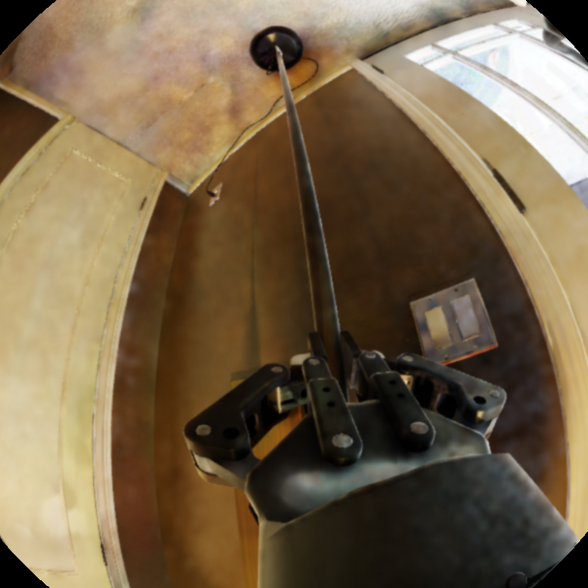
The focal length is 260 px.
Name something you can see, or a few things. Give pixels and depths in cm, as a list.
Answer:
- light switch rocker [441,341]: 34.2 cm
- floor lamp [283,46]: 72.1 cm

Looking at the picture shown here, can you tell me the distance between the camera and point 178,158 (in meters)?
1.226

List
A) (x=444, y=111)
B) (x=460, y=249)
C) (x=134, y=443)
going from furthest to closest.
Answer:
(x=134, y=443) > (x=444, y=111) > (x=460, y=249)

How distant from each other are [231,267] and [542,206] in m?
0.796

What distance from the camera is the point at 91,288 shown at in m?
0.782

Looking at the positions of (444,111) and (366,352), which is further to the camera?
(444,111)

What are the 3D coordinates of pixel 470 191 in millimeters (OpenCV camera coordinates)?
(329, -192, 384)

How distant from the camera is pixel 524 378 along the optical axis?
0.247 m

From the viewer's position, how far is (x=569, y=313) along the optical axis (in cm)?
21.9

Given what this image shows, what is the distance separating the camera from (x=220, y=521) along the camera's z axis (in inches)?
18.18

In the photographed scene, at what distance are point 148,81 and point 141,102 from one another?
0.410 feet

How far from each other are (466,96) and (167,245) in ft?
4.334

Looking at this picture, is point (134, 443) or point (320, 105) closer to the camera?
point (134, 443)

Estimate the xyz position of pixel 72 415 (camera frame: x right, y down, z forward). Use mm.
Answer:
(-722, 395, 564)

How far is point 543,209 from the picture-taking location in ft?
0.923

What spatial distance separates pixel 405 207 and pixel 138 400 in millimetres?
1028

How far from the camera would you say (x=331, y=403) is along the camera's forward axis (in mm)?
85

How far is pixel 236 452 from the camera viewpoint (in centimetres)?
7.1
